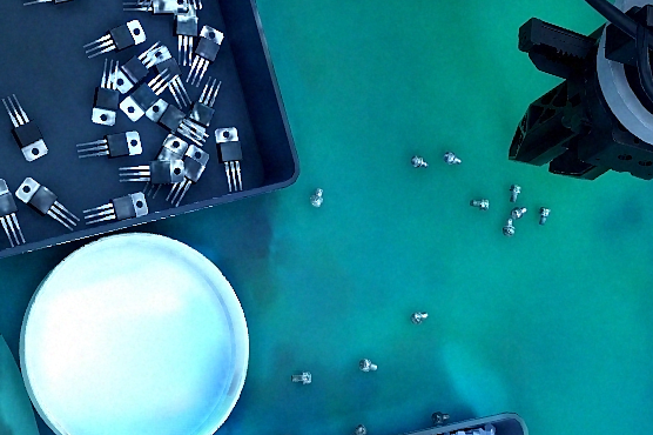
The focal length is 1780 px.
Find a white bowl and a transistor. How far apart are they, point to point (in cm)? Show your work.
White bowl: at (139, 323), depth ≈ 76.8 cm
Transistor: at (160, 6), depth ≈ 78.7 cm
Gap in the image plane ≈ 13.9 cm
Depth gap = 78.7 − 76.8 = 1.9 cm
Total distance = √(gap in the image plane² + depth gap²) = √(13.9² + 1.9²) = 14.0 cm
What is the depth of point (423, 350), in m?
0.821
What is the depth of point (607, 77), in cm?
72.7
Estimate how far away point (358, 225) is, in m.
0.818
